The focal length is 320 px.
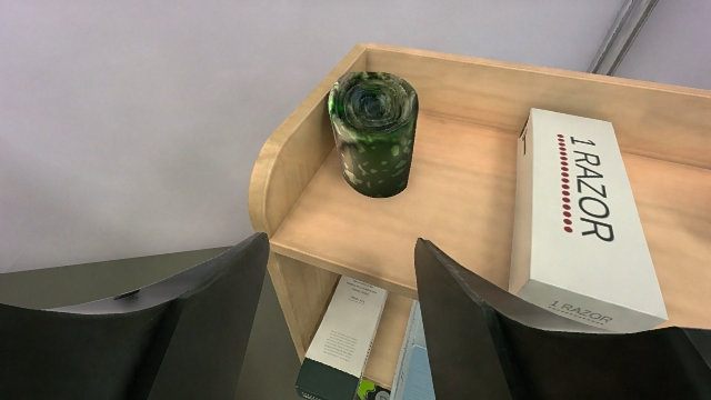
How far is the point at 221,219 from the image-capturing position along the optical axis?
0.662 metres

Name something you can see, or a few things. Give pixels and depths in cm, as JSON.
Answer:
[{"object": "green cylinder", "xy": [374, 120], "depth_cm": 22.2}]

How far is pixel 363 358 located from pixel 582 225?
0.243m

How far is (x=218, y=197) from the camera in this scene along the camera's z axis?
0.616 m

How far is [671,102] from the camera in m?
0.239

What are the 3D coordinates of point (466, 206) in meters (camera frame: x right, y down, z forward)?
(0.080, 0.004, 0.231)

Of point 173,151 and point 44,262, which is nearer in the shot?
point 173,151

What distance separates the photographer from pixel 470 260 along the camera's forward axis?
0.199 metres

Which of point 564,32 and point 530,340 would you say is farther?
point 564,32

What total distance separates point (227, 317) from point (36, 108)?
55.3 centimetres

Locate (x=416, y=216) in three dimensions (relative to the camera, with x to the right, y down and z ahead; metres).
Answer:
(0.042, 0.011, 0.224)

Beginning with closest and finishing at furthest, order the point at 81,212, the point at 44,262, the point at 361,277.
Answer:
the point at 361,277, the point at 81,212, the point at 44,262

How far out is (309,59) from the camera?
0.455 metres

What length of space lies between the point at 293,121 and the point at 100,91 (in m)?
0.404

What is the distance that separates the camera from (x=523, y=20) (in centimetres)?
46.1

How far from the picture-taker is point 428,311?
12.8 centimetres

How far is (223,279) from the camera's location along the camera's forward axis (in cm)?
9.9

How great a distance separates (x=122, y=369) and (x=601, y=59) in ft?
2.217
